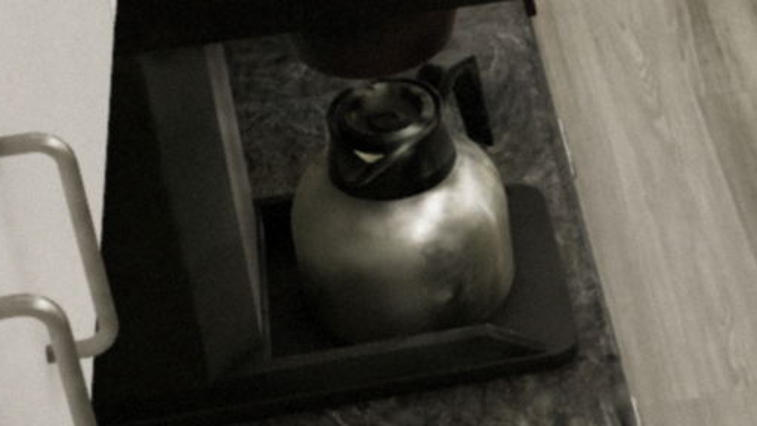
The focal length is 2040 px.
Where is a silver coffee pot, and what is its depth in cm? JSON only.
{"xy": [355, 224], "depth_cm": 150.7}
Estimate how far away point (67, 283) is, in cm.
87.4
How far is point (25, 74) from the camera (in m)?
0.847
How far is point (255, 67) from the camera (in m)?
1.920
